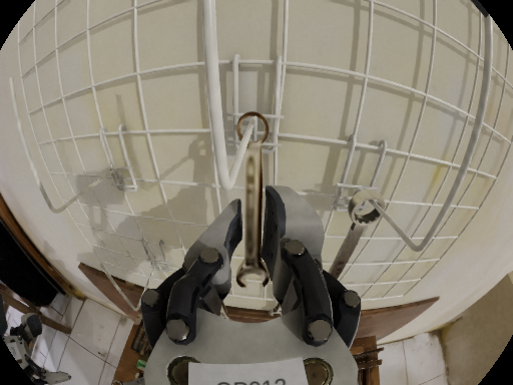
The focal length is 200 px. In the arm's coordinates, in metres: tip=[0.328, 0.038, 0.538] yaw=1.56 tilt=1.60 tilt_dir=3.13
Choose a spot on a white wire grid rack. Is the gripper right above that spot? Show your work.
White wire grid rack: pixel (198, 130)
Spot straight below the gripper: (250, 339)
Offset right in the picture ≈ -0.042 m
Offset up in the picture ≈ 0.047 m
Picture right, in the arm's axes = (cos(yaw), sin(yaw)) = (cos(1.56), sin(1.56)) = (0.011, 1.000)
Picture up, in the arm's axes = (-sin(yaw), cos(yaw)) = (-1.000, 0.011)
Move = offset right × picture right + offset up × picture up = -0.042 × (0.011, 1.000) + 0.047 × (-1.000, 0.011) = (-0.047, -0.041) m
Target = tip + move = (0.328, 0.038) + (-0.047, -0.041) = (0.281, -0.003) m
Distance to move = √((-0.047)² + (-0.041)²) = 0.062 m
Lined up (within 0.02 m)? 0.062 ≥ 0.02, so no
